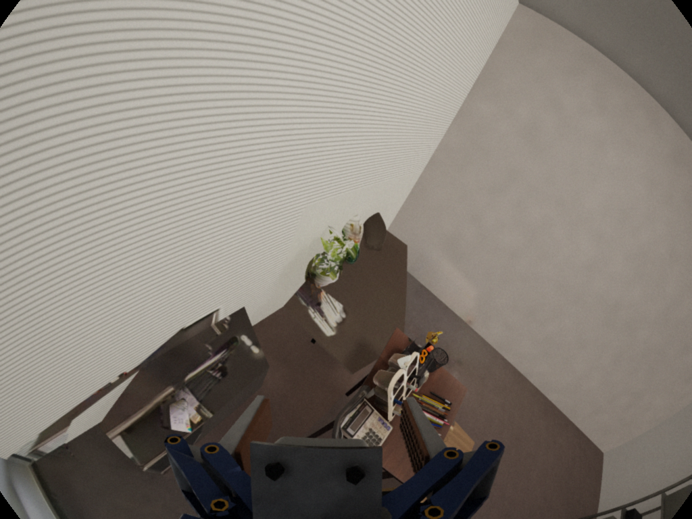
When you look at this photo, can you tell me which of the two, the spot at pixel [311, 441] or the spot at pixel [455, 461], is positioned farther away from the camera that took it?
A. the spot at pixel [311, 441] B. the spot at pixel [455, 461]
B
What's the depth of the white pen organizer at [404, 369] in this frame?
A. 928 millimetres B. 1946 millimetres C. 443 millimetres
A
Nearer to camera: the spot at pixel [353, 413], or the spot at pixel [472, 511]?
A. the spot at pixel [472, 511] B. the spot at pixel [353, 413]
A
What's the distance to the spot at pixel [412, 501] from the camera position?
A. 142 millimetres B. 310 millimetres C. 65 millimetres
C
